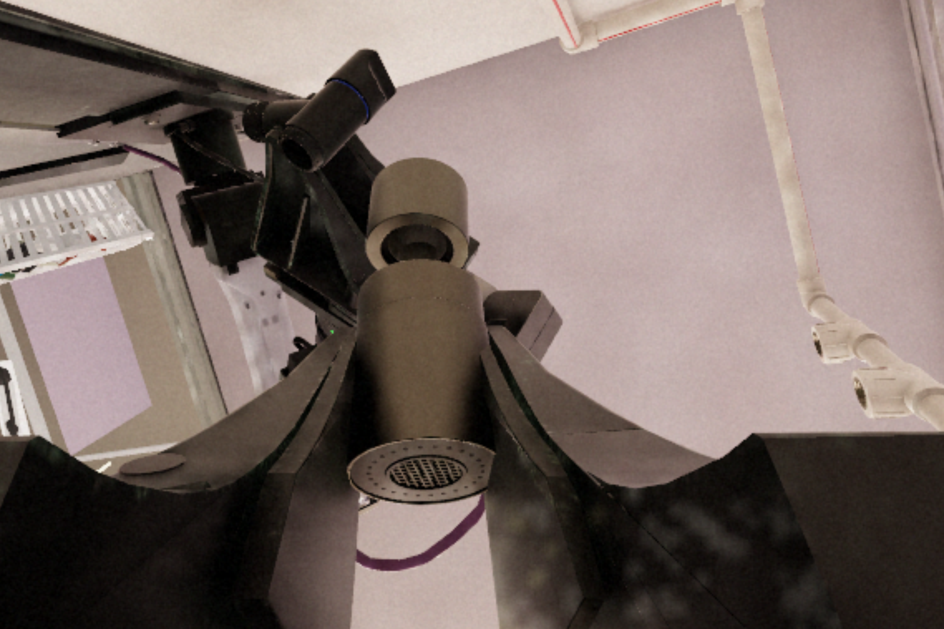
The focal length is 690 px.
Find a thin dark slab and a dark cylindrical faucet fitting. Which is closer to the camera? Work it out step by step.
Thin dark slab: pixel (97, 156), depth ≈ 74.1 cm
Dark cylindrical faucet fitting: pixel (420, 329), depth ≈ 12.6 cm
Comparison: 12.6 < 74.1
Closer: dark cylindrical faucet fitting
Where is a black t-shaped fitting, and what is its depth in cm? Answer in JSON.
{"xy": [330, 107], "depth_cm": 30.2}
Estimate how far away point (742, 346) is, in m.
0.934
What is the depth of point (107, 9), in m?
0.382
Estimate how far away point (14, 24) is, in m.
0.395
